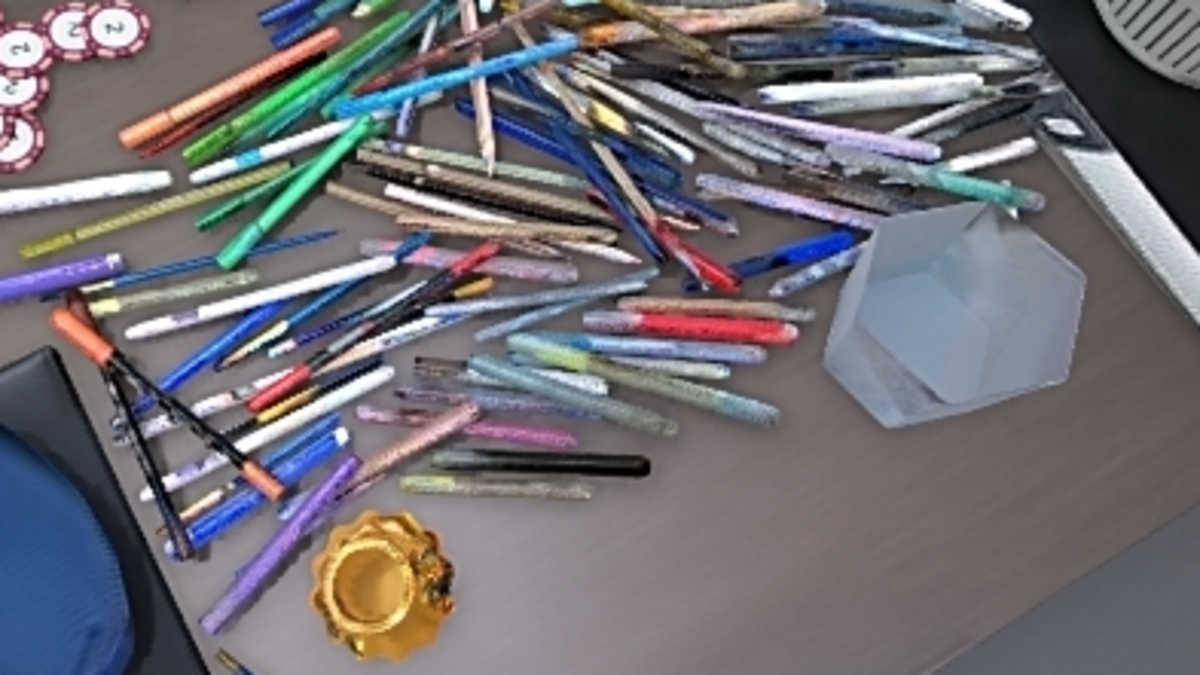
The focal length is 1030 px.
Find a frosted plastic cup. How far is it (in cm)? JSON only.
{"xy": [975, 264], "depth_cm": 56.6}
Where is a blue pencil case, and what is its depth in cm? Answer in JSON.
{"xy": [13, 536], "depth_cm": 51.4}
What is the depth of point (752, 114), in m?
0.606
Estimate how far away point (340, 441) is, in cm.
55.7
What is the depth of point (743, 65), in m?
0.618
